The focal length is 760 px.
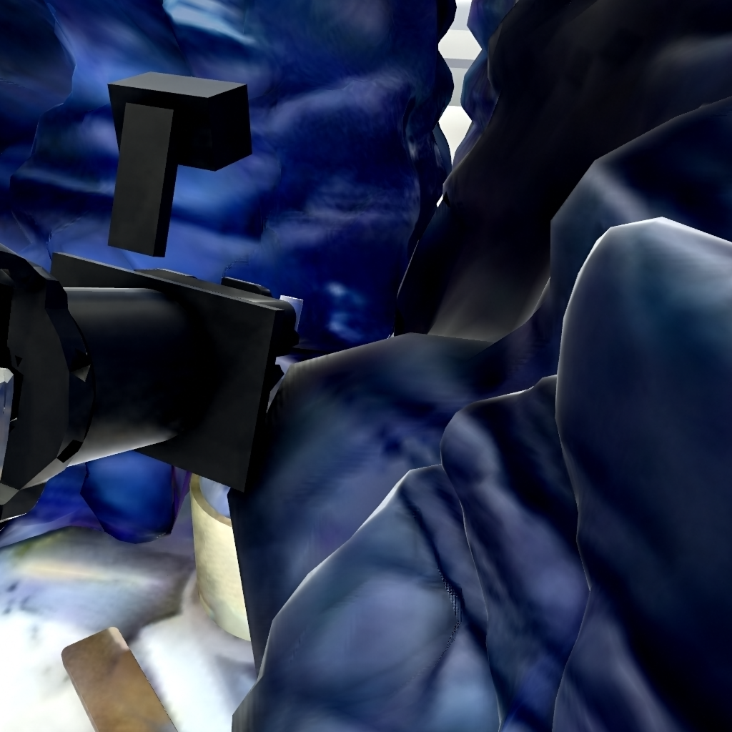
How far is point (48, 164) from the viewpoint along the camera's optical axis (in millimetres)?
357

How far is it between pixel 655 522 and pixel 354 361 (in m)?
0.146

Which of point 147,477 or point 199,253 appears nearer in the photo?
point 199,253

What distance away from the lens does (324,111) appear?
38.6cm

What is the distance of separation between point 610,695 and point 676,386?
0.064 meters

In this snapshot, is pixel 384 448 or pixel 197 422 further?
pixel 197 422

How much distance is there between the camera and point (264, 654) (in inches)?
9.21

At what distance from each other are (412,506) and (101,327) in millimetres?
107

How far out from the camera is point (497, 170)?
0.354 m

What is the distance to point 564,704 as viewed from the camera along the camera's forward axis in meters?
0.161

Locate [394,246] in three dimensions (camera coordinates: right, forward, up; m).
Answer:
(0.015, 0.411, 0.064)

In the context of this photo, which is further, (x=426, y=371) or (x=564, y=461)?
(x=426, y=371)

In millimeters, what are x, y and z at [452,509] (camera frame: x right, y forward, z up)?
(24, 214, -40)

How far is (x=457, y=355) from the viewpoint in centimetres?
26.8

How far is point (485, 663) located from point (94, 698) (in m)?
0.213

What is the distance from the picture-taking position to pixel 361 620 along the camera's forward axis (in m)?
0.211

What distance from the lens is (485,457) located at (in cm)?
21.1
